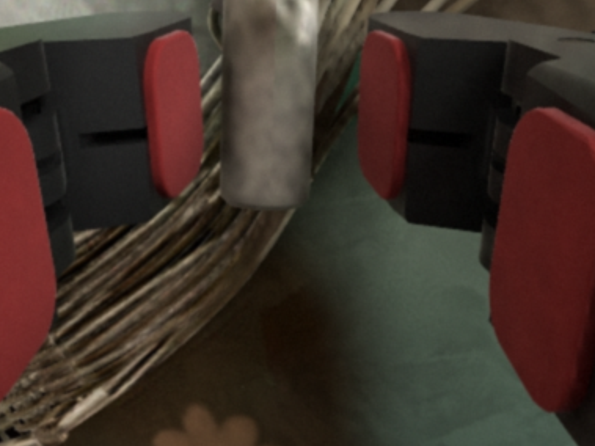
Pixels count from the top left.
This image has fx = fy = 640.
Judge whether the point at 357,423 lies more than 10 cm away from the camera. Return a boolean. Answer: True
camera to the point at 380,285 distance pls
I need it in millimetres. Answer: 206 mm
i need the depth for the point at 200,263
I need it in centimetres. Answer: 21.4 cm
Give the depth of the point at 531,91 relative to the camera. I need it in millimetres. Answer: 85 mm
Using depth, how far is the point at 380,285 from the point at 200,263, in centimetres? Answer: 6.0 cm
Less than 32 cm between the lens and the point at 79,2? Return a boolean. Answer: True
